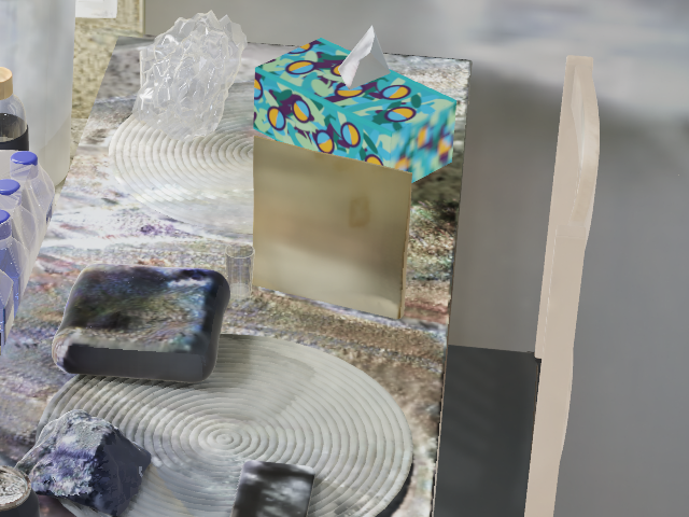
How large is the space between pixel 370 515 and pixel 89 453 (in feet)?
0.880

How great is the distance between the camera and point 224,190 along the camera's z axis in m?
2.700

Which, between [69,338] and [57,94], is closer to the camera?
[69,338]

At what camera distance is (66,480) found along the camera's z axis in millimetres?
2195

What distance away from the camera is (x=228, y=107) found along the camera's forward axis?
2870 millimetres

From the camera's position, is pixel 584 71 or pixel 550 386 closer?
pixel 550 386

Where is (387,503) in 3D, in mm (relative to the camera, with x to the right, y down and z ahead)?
(40, 231, 2226)

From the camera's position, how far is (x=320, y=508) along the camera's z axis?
7.267ft

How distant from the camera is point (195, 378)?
2.349 meters

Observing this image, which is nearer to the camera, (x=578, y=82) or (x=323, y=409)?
(x=323, y=409)

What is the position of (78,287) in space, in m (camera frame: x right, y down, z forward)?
(-0.275, 0.029, 2.439)

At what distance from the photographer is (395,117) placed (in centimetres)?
269.0

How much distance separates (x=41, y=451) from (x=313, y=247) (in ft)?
1.327

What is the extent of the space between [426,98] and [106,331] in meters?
0.558

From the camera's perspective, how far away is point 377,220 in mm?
2434

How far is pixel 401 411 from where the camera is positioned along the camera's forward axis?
2350mm

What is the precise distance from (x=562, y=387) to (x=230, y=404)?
43.1cm
